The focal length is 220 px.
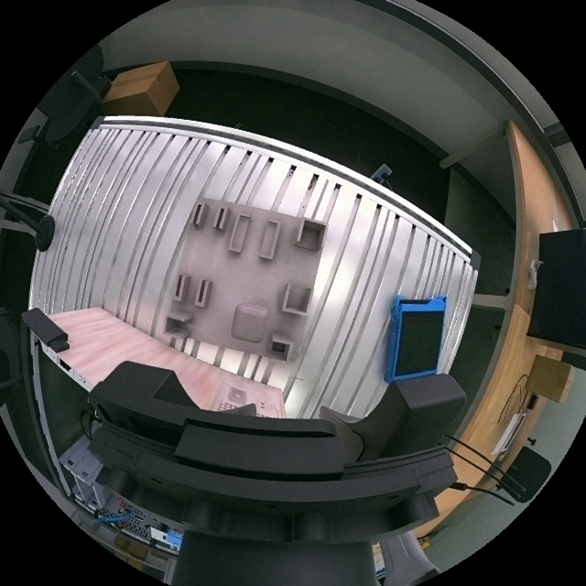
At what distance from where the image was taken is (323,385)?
1.104ft

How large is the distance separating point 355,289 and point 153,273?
1.064 feet

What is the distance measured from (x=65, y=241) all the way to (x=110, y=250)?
154mm

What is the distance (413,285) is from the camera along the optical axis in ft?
1.148

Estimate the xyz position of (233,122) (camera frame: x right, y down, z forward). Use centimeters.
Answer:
(-37.5, -106.9, 104.1)

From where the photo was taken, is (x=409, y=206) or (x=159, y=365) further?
(x=409, y=206)

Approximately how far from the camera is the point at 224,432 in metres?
0.033

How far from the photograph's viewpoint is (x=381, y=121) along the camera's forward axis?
1145mm

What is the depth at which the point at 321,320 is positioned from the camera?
33.2 cm

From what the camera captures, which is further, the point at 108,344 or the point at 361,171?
the point at 361,171

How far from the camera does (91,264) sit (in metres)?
0.278

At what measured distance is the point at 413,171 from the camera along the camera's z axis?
1189 millimetres

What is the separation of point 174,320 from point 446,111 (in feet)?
5.625

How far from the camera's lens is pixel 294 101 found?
42.19 inches

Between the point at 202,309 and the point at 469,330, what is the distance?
1850mm

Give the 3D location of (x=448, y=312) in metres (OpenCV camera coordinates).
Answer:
(0.314, 0.040, 0.364)

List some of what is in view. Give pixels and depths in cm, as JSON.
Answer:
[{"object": "parts holder tray", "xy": [242, 298], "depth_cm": 31.3}, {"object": "hard drive", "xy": [417, 316], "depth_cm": 32.6}]

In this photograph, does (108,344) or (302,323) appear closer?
(108,344)
